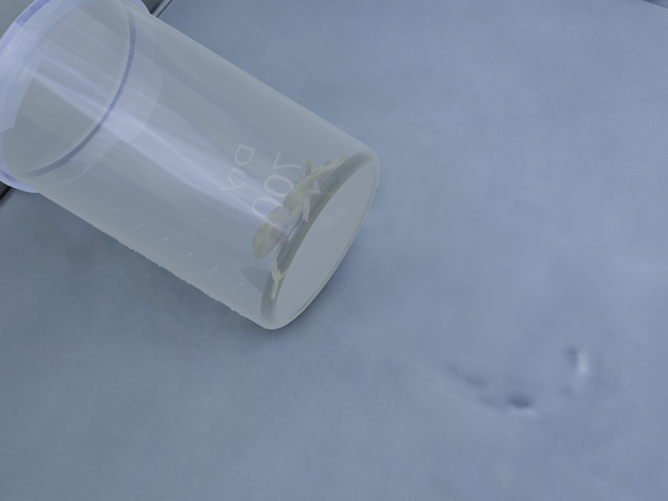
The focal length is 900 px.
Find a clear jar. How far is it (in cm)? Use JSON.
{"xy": [271, 185], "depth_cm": 32.9}
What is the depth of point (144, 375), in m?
0.35
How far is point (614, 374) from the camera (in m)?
0.40
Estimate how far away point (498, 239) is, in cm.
45.1
